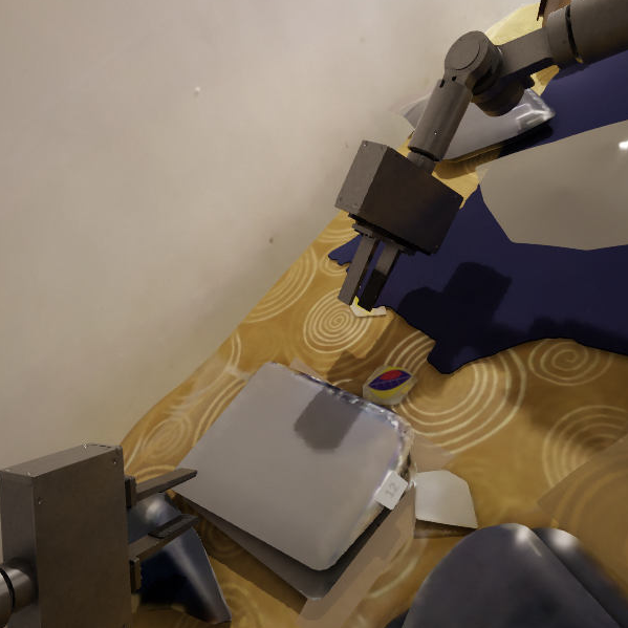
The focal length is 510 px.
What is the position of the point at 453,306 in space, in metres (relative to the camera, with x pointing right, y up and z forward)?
(0.185, 0.010, 0.672)

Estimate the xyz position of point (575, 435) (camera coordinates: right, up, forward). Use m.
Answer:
(0.266, -0.124, 0.516)

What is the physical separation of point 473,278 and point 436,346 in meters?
0.12

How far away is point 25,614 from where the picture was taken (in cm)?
38.3

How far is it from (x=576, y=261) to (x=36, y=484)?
0.63 metres

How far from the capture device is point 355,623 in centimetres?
48.9

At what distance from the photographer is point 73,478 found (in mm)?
402

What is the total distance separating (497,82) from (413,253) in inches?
8.80

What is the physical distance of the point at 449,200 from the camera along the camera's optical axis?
2.136 ft

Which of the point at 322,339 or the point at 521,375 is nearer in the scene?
the point at 521,375

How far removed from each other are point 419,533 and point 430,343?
0.24 m

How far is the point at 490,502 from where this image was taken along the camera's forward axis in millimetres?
509

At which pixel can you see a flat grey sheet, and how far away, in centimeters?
(598, 176), 66.9 centimeters

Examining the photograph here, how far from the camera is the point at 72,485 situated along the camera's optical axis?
401 millimetres

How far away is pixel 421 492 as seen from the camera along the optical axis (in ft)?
1.74

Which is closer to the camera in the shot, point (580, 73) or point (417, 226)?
point (417, 226)

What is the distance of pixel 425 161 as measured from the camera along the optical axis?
23.89 inches

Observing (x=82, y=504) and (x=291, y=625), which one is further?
(x=291, y=625)
